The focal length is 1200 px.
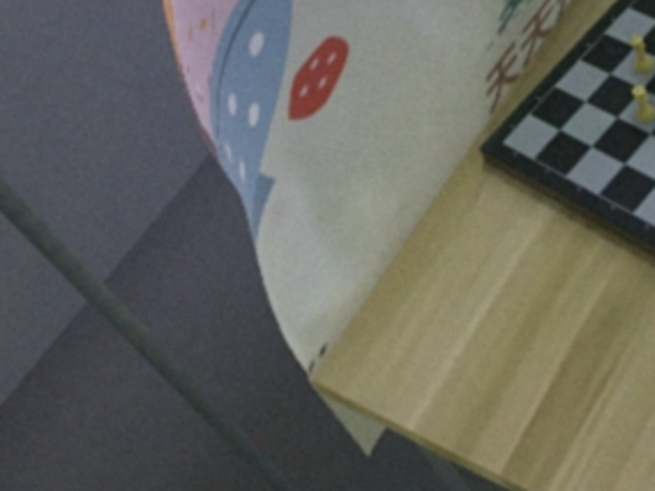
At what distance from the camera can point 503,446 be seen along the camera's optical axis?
906 millimetres

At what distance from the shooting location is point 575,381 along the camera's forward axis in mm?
913

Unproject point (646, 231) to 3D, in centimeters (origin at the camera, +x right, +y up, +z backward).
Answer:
(25.6, 1.0, -94.1)

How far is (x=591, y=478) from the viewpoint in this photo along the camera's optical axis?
86.5 cm

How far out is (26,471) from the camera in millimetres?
2027

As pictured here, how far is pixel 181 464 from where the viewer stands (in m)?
1.923

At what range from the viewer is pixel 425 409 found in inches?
37.38

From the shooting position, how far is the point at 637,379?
0.894 m

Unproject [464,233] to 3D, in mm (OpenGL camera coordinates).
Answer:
(119, 10, -1032)

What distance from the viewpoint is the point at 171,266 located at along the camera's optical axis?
85.43 inches

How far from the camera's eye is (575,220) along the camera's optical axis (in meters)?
0.998

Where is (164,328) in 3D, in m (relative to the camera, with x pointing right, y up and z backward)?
(-0.270, -0.139, -2.093)

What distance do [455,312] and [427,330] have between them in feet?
0.090
